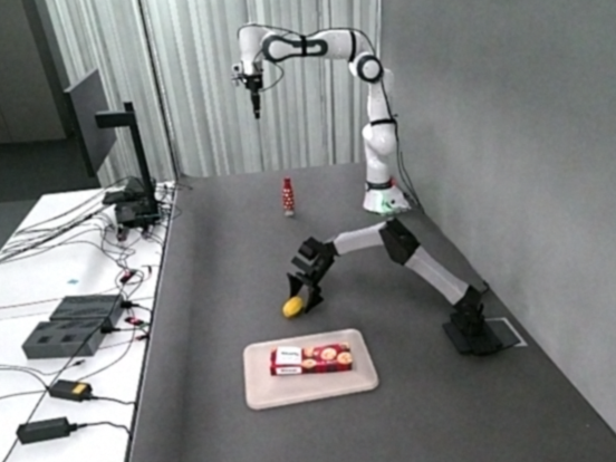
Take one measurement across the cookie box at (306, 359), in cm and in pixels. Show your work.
Actual size ≈ 23.3 cm
Endpoints: (270, 362), (351, 357)
Size in the image = √((351 - 270)² + (362 - 357)²) = 81 px
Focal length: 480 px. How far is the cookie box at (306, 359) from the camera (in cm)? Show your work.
Distance = focal length × actual size / size in the image = 480 × 23.3 / 81 = 138.1 cm
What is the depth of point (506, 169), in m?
1.550
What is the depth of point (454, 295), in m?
1.443
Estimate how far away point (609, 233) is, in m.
1.134
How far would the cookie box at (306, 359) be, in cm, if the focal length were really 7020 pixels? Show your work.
Distance = focal length × actual size / size in the image = 7020 × 23.3 / 81 = 2019.3 cm
